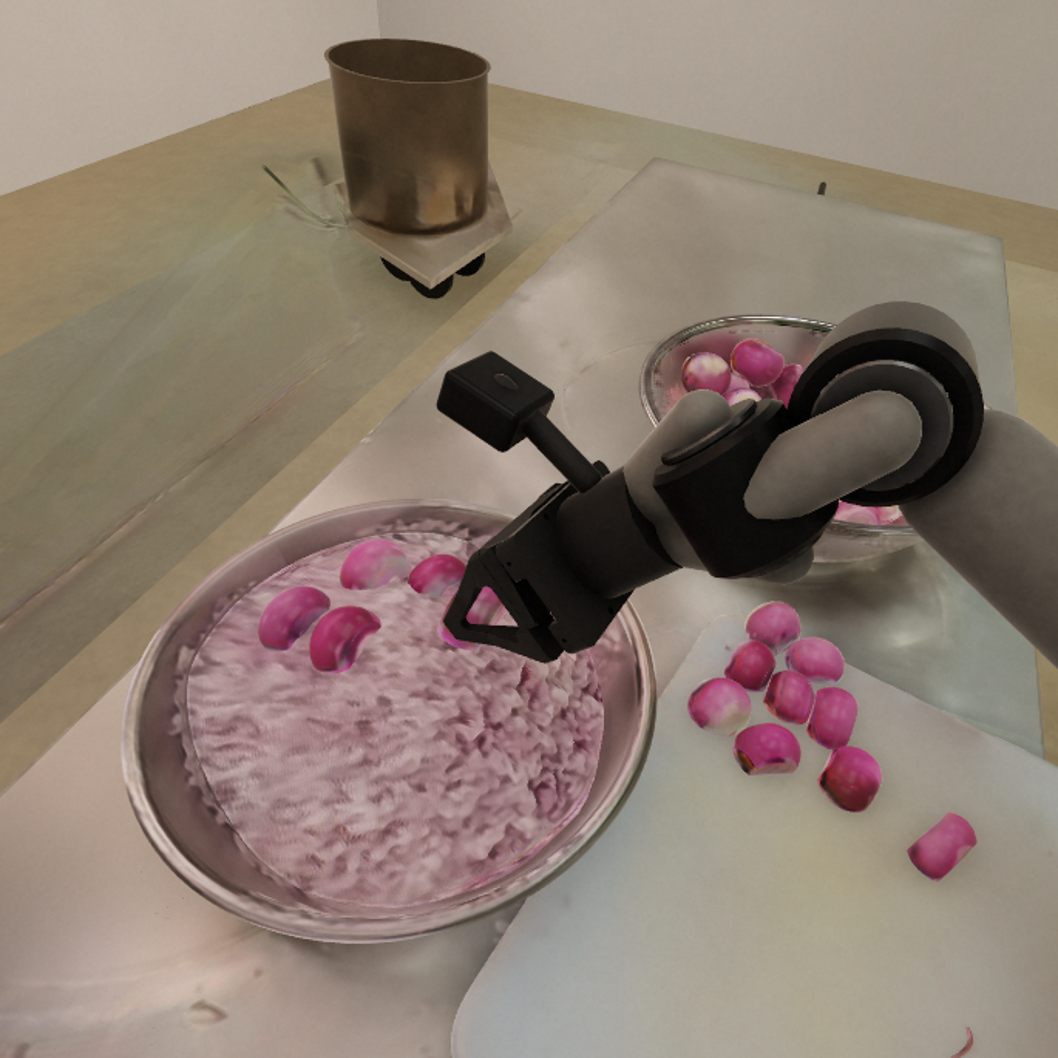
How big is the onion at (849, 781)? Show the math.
Actual size ≈ 4.6 cm
Endpoints: (837, 806), (865, 750)
Size in the image = √((865 − 837)² + (806 − 750)²) = 63 px
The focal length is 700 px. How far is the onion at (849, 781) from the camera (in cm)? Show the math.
Depth = focal length × actual size ÷ size in the image = 700 × 4.6 ÷ 63 = 51.1 cm
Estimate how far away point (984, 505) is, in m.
0.244
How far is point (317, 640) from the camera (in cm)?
41.9
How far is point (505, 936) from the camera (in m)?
0.424
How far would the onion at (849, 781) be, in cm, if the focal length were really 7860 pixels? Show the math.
Depth = focal length × actual size ÷ size in the image = 7860 × 4.6 ÷ 63 = 573.9 cm
